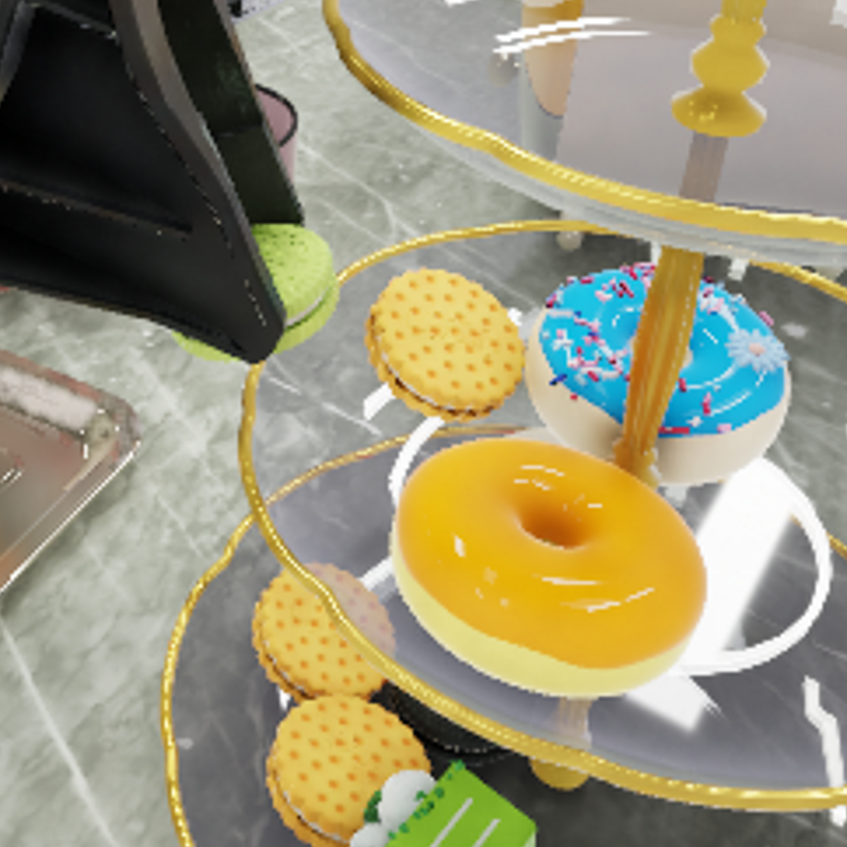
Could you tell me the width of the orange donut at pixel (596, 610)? 6.7 cm.
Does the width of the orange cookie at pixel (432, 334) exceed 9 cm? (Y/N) N.
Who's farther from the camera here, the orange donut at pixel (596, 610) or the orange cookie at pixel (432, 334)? The orange cookie.
